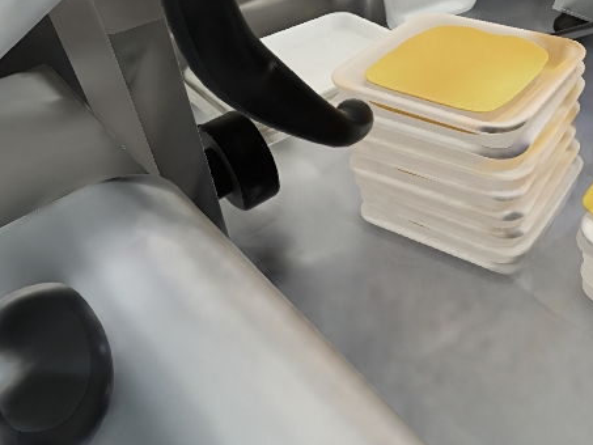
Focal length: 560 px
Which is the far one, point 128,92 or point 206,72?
Point 128,92
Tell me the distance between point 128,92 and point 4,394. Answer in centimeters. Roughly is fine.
16 cm
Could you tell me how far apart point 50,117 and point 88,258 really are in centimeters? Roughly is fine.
23 cm
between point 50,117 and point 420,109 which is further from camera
Point 50,117
